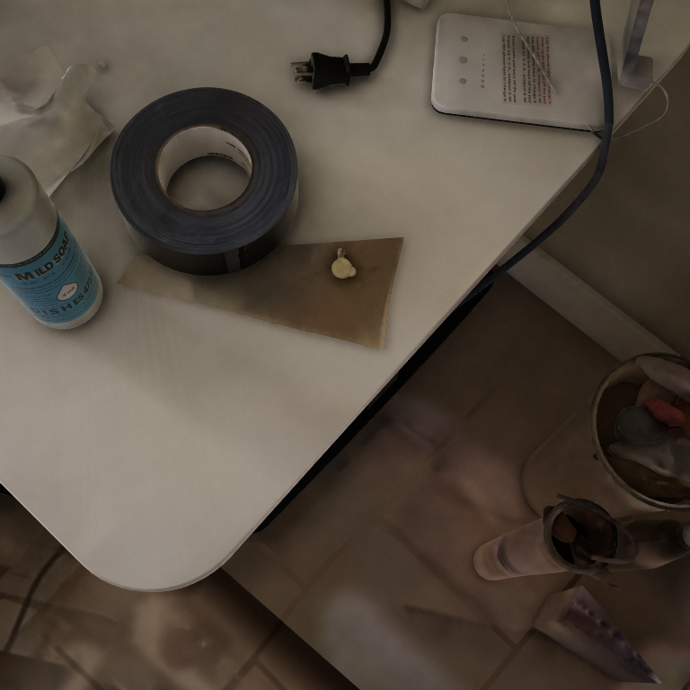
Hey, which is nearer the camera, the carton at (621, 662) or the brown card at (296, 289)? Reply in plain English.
Between the carton at (621, 662) and the brown card at (296, 289), the lens is nearest to the brown card.
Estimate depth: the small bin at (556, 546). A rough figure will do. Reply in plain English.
From the lens, the small bin at (556, 546) is about 38 inches away.
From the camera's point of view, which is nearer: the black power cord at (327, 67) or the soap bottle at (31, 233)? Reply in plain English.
The black power cord at (327, 67) and the soap bottle at (31, 233) differ in depth, and the closer of them is the soap bottle.
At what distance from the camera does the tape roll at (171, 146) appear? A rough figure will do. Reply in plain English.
Seen from the camera, the tape roll at (171, 146) lies at a depth of 26 inches.
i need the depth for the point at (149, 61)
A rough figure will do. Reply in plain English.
Along the camera's viewing axis, the point at (149, 61) is 29 inches out.
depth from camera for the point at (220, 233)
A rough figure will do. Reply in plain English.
The point at (220, 233) sits 25 inches from the camera.
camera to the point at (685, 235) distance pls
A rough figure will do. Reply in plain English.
The photo places the point at (685, 235) at a depth of 44 inches.
